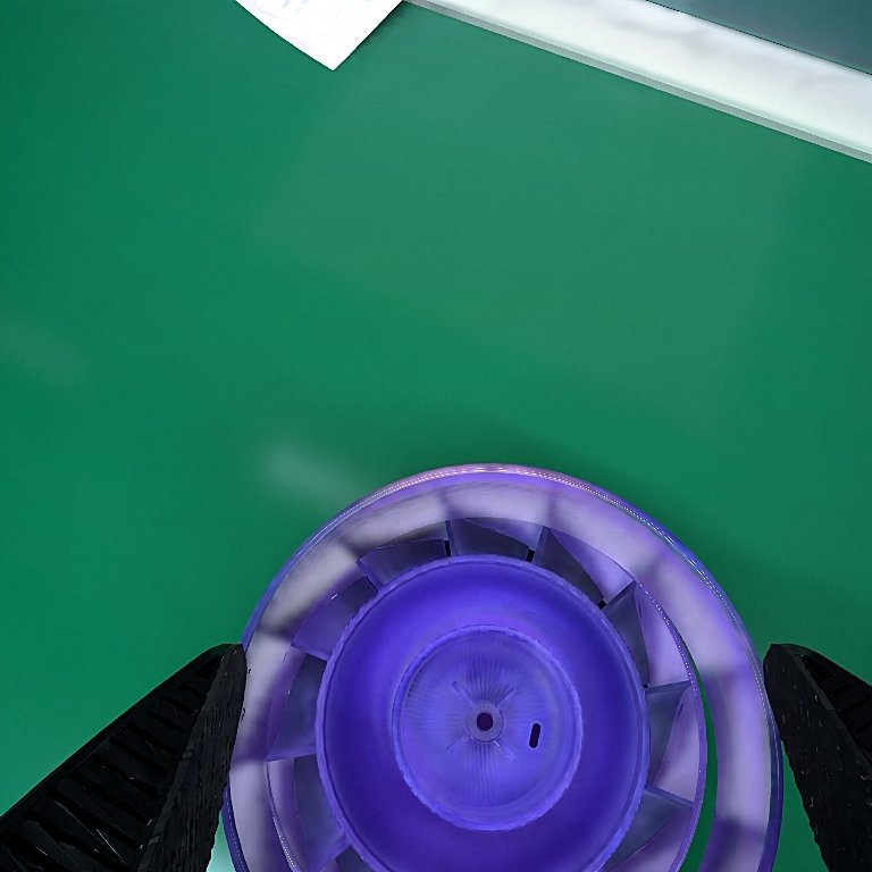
Operator: how much further does the gripper need to advance to be level with the spot at (207, 108)
Round it.
Robot: 11 inches
Operator: What forward advance puts the fingertips level with the spot at (669, 112)? Round it.
Robot: 11 inches
Operator: Right or left: which way to slide the gripper toward the spot at (669, 112)?
Robot: Right
